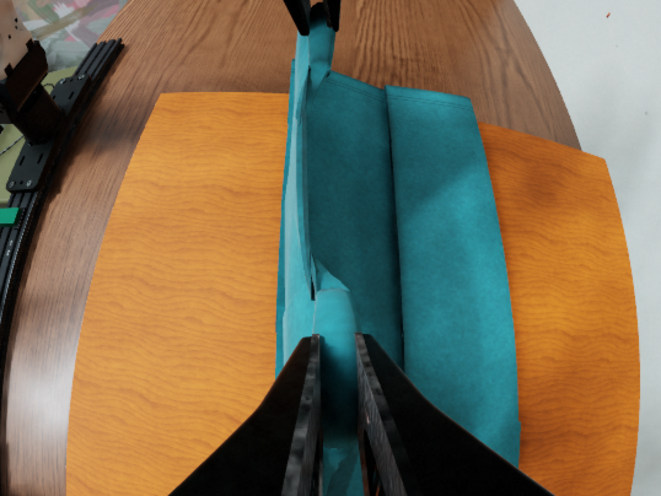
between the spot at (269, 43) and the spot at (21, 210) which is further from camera spot at (269, 43)
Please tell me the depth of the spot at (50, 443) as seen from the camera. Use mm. 250
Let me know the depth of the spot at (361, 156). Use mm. 253
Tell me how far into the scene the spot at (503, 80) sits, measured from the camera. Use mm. 459
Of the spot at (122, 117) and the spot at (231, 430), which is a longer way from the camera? spot at (122, 117)
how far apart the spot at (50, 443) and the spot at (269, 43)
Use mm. 586
